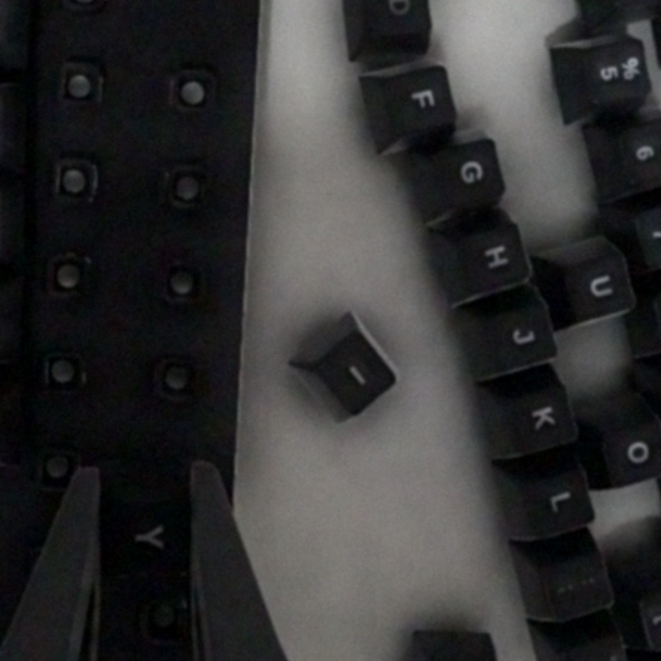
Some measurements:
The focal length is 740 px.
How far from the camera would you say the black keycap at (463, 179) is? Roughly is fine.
17 cm

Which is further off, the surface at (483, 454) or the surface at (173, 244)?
The surface at (483, 454)

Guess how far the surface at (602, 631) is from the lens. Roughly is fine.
19 cm

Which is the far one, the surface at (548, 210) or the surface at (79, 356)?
The surface at (548, 210)

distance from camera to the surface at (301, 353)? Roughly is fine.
17 cm

